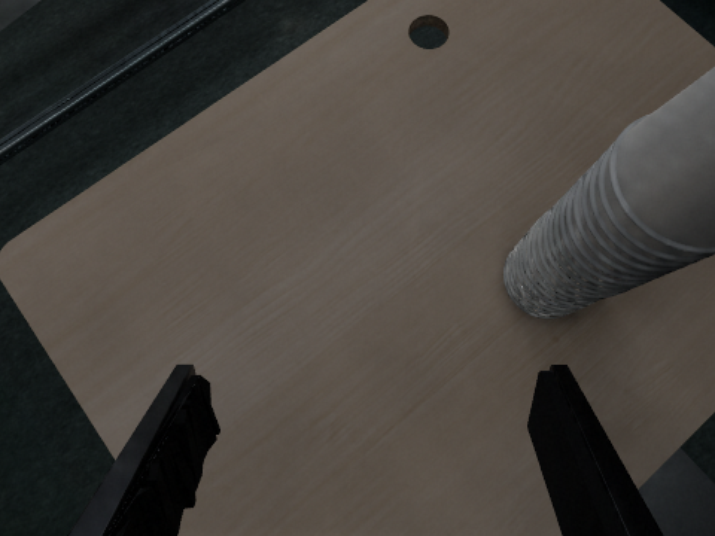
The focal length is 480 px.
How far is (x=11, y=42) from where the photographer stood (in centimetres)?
151.0

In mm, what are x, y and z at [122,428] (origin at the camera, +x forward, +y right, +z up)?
(472, -224, -154)

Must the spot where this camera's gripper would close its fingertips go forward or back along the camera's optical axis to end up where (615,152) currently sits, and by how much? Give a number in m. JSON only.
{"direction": "forward", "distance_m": 0.147}

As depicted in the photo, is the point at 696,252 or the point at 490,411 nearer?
the point at 696,252

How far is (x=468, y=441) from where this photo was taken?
449mm

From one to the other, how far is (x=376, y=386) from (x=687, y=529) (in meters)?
0.612

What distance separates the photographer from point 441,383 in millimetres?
465

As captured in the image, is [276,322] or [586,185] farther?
[276,322]

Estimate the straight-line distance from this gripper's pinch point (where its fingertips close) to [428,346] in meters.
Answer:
0.369

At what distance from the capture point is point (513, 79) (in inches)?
21.55

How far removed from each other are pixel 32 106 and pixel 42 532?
1.143m

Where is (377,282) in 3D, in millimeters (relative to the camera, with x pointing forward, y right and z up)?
(495, 22, -15)

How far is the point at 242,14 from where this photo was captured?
150.3 cm

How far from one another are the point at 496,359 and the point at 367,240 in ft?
0.592

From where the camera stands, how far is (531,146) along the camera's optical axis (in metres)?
0.524

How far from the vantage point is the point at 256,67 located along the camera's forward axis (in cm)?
145.0

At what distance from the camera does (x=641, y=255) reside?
274 millimetres

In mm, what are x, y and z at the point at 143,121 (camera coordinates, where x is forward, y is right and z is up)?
(1419, -614, 424)

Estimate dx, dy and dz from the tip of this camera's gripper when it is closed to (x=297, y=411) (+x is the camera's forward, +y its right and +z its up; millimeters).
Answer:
(351, -61, -108)

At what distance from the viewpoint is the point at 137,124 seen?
1.417 metres

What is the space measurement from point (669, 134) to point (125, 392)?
0.493m

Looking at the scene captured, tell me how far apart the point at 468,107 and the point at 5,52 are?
1.592m

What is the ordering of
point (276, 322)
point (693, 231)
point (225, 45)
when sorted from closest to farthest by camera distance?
point (693, 231), point (276, 322), point (225, 45)

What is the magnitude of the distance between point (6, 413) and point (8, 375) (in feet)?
0.296

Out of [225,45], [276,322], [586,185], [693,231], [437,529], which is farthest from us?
[225,45]

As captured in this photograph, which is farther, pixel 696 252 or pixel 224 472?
pixel 224 472

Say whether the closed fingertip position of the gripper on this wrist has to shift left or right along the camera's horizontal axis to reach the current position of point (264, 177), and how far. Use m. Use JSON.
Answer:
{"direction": "left", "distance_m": 0.105}
